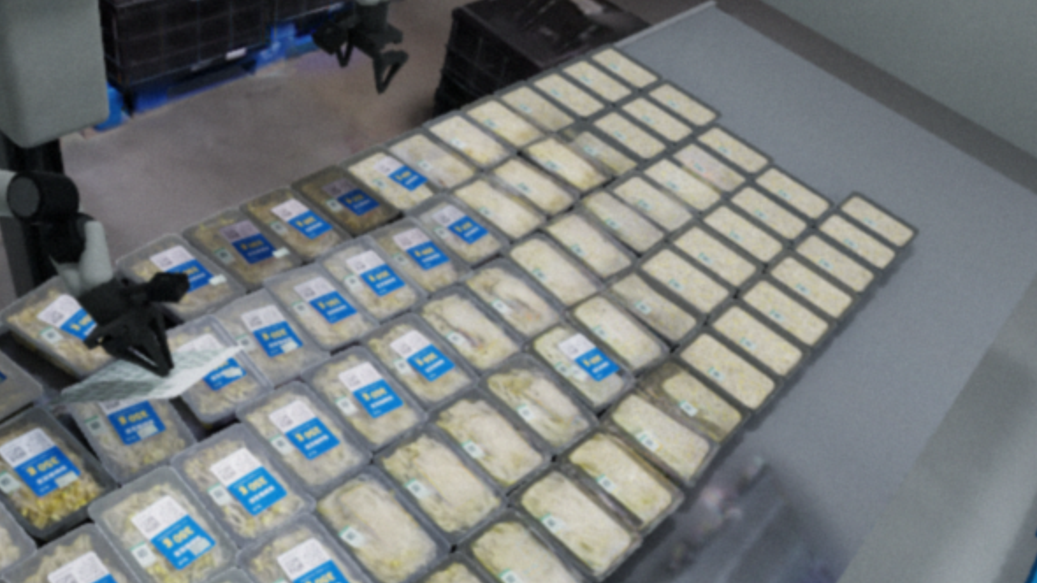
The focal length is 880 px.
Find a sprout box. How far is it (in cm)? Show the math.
Position in the image: (496, 443)
Endpoints: (448, 400), (530, 477)
Apparent size = sqrt((530 - 448)^2 + (477 - 400)^2) = 112 px
Physical size ≈ 18.3 cm
Depth = focal length * physical size / apparent size = 880 * 18.3 / 112 = 143.8 cm
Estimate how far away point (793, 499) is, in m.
1.50
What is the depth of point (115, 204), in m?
2.73
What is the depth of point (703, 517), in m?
1.43
